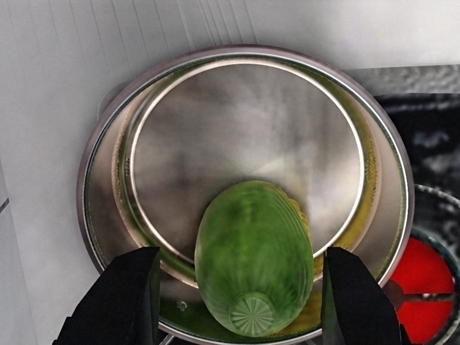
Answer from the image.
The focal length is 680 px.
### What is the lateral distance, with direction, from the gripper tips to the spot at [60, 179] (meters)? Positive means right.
-0.060

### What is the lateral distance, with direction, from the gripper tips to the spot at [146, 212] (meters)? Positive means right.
-0.031

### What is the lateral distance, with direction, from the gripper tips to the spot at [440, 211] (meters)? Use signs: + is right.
0.067

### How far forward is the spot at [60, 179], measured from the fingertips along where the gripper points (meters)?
0.048

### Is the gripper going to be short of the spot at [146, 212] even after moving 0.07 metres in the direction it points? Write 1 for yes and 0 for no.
0

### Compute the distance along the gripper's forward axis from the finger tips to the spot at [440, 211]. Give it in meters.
0.039

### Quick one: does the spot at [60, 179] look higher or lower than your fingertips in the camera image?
higher

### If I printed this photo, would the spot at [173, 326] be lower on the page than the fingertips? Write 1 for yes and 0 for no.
1

